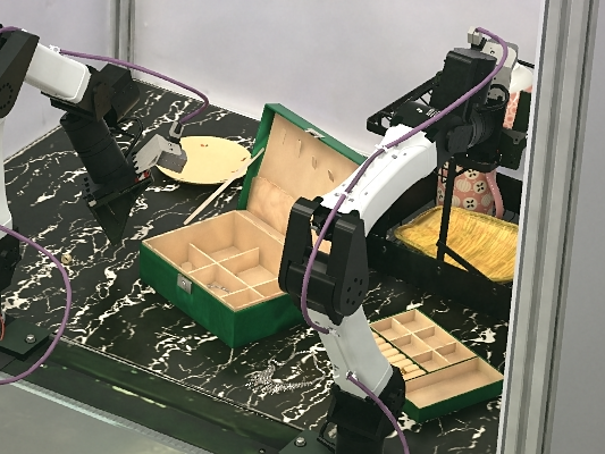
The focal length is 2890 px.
Query: Roughly how far is the point at column 560, row 356 from the point at column 496, row 246 in the actual scene?
Result: 3.4 feet
Query: What's the camera's distance to the point at column 475, row 62?
Result: 11.9 feet
Query: distance from camera to the point at column 380, row 266?
Result: 13.6 feet
Query: how far away is the point at column 41, row 303 from the camera in this shot
Result: 13.4 feet
